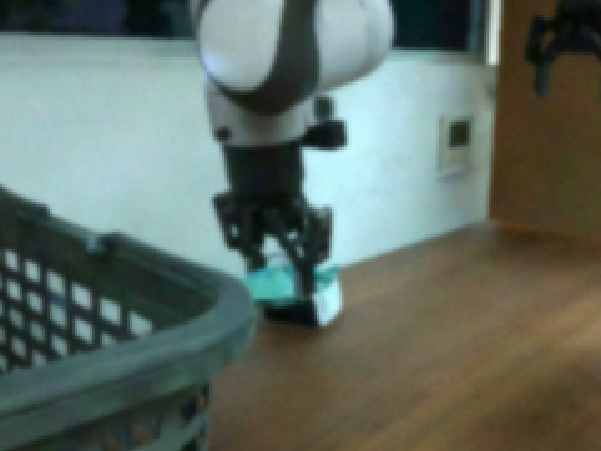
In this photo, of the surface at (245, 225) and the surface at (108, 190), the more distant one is the surface at (108, 190).
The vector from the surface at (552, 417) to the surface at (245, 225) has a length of 400 mm.
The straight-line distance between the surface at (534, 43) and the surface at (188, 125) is 491 mm.
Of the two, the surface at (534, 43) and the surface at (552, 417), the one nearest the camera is the surface at (552, 417).
